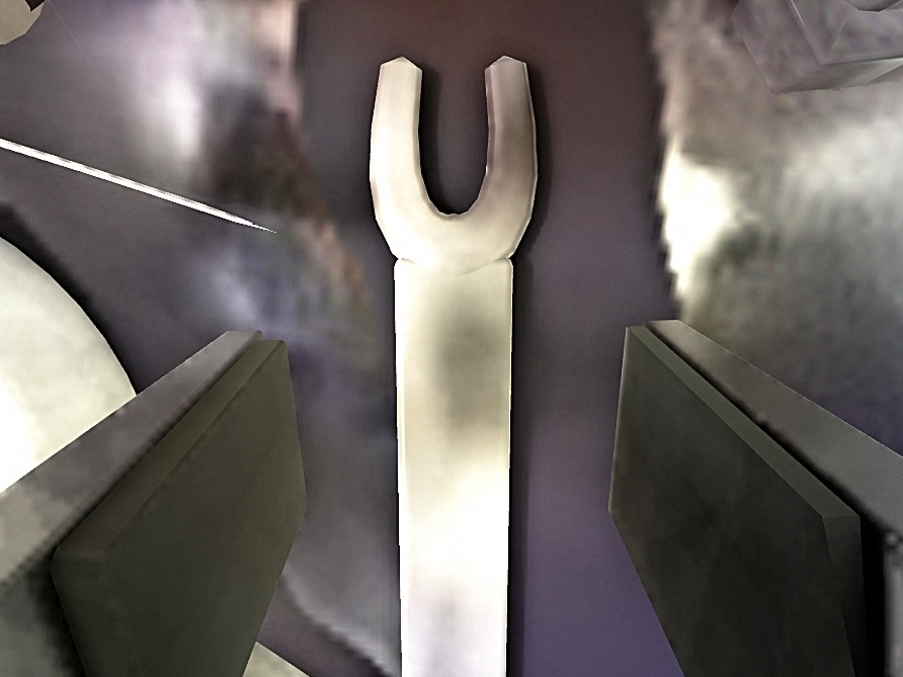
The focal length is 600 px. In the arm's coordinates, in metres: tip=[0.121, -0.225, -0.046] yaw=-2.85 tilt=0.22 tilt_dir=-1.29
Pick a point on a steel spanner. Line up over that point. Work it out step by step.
Steel spanner: pixel (440, 593)
Where the gripper would land: (450, 387)
Offset right in the picture ≈ -0.003 m
Offset up in the picture ≈ -0.037 m
Picture right, in the arm's axes = (cos(yaw), sin(yaw)) = (cos(-2.85), sin(-2.85)) = (-0.958, -0.287)
Picture up, in the arm's axes = (-sin(yaw), cos(yaw)) = (0.287, -0.958)
Move = offset right × picture right + offset up × picture up = -0.003 × (-0.958, -0.287) + (-0.037) × (0.287, -0.958) = (-0.008, 0.036) m
New position = tip + move = (0.121, -0.225) + (-0.008, 0.036) = (0.113, -0.189) m
Length of the move = √((-0.008)² + 0.036²) = 0.037 m
Lined up before the move (within 0.02 m)? 0.037 ≥ 0.02, so no
